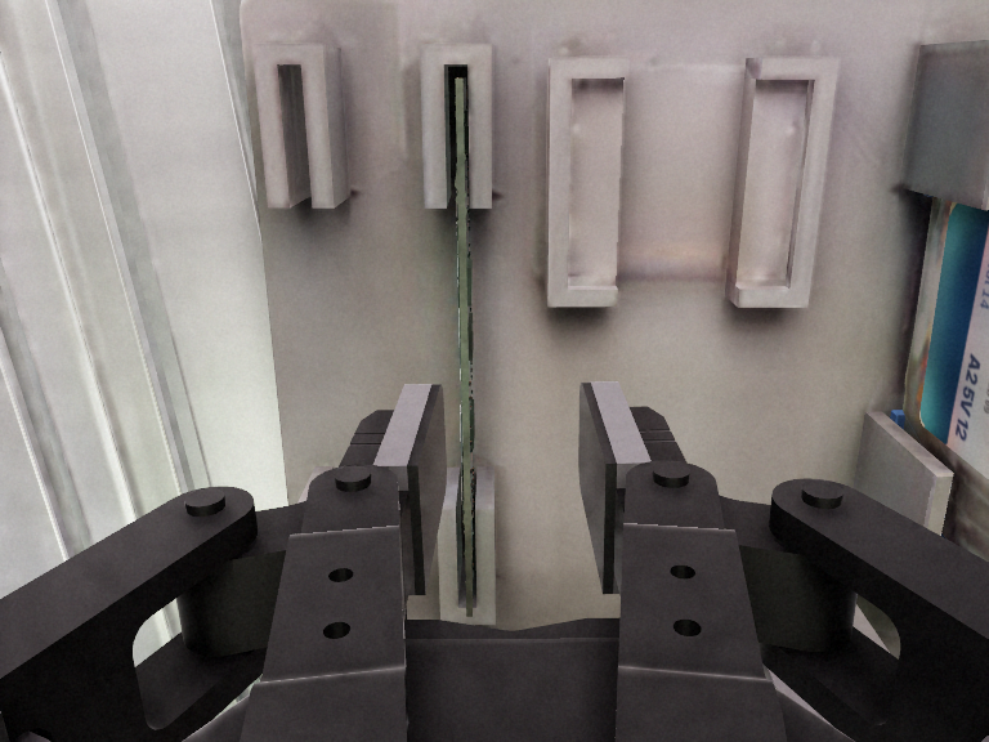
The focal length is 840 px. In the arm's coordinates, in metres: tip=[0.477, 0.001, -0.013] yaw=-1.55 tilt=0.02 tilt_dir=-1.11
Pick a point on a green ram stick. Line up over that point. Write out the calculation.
Green ram stick: at (465, 266)
Spot straight below the gripper: (506, 328)
Error right in the picture ~ -0.009 m
Error up in the picture ~ 0.024 m
Picture right, in the arm's axes = (cos(yaw), sin(yaw)) = (cos(-1.55), sin(-1.55)) = (0.021, -1.000)
Picture up, in the arm's axes = (-sin(yaw), cos(yaw)) = (1.000, 0.021)
Move = error right * picture right + error up * picture up = -0.009 * (0.021, -1.000) + 0.024 * (1.000, 0.021) = (0.024, 0.010) m
Target = tip + move = (0.477, 0.001) + (0.024, 0.010) = (0.501, 0.011) m
Length of the move = sqrt(0.024**2 + 0.010**2) = 0.026 m
Lined up before the move (within 0.02 m)? 0.026 >= 0.02, so no
